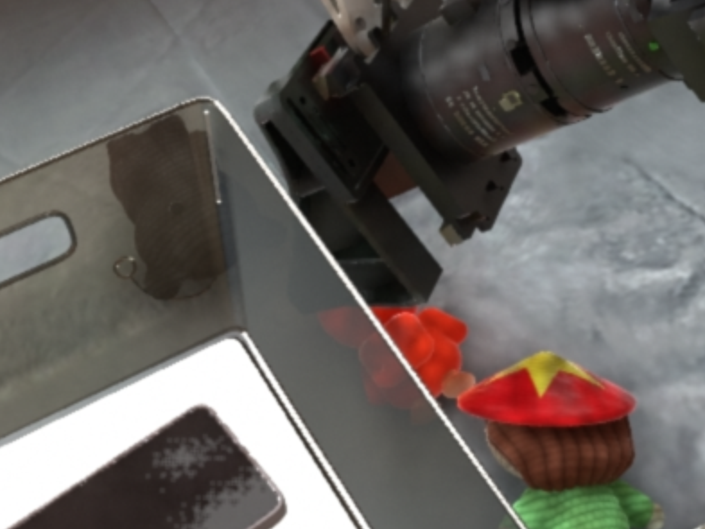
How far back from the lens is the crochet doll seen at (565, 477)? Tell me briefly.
Estimated at 52.8 cm.
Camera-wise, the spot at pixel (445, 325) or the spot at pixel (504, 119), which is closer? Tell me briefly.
The spot at pixel (504, 119) is the nearer one.
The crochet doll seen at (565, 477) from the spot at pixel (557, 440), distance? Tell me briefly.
About 1.5 cm.
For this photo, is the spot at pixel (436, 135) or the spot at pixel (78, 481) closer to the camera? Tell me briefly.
I'd say the spot at pixel (436, 135).
